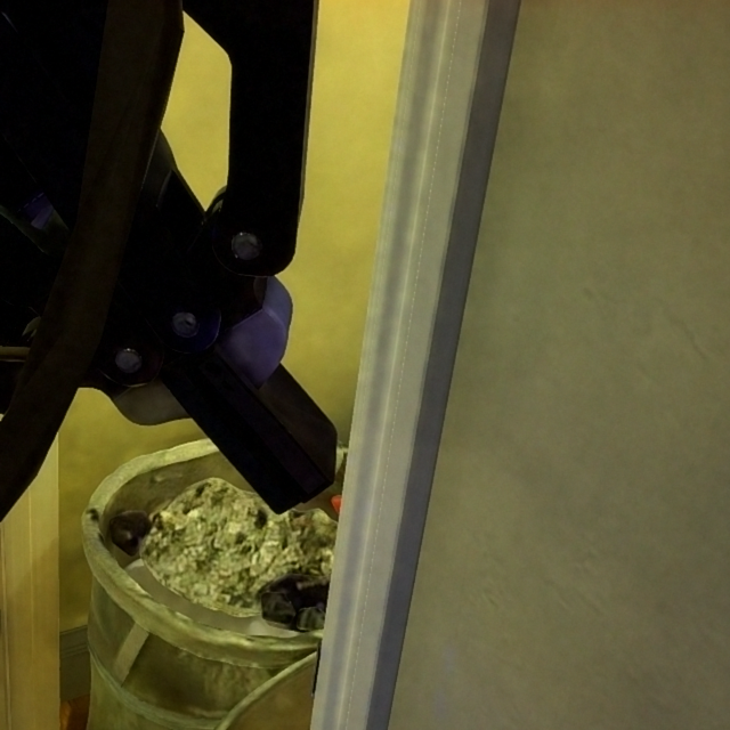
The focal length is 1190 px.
Between the surface at (376, 104) and the surface at (562, 440), the one that comes first in depth is the surface at (562, 440).
The depth of the surface at (78, 631) is 182 cm.
Of the surface at (22, 438) and the surface at (89, 594), the lower depth value goes to the surface at (22, 438).
The camera is separated from the surface at (62, 362) by 9 cm.
The Euclidean distance from the surface at (62, 362) to the surface at (89, 594) measures 178 cm.
The surface at (38, 339) sits 9 cm from the camera.
